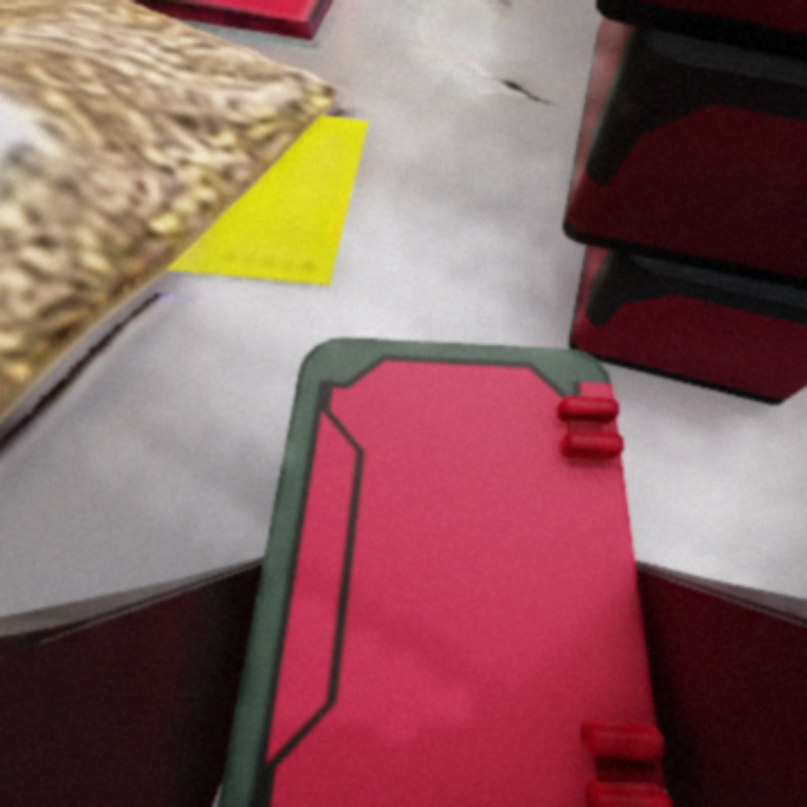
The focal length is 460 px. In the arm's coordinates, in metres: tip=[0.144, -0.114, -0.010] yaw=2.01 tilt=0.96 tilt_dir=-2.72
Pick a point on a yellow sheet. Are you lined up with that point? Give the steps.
Yellow sheet: at (290, 245)
Spot straight below the gripper: (438, 572)
Error right in the picture ≈ -0.055 m
Error up in the picture ≈ 0.113 m
Picture right, in the arm's axes = (cos(yaw), sin(yaw)) = (cos(2.01), sin(2.01)) = (-0.425, 0.905)
Picture up, in the arm's axes = (-sin(yaw), cos(yaw)) = (-0.905, -0.425)
Move = error right * picture right + error up * picture up = -0.055 * (-0.425, 0.905) + 0.113 * (-0.905, -0.425) = (-0.079, -0.098) m
New position = tip + move = (0.144, -0.114) + (-0.079, -0.098) = (0.065, -0.212) m
Distance to move = sqrt((-0.079)^2 + (-0.098)^2) = 0.126 m
Lined up (within 0.02 m)? 0.126 >= 0.02, so no
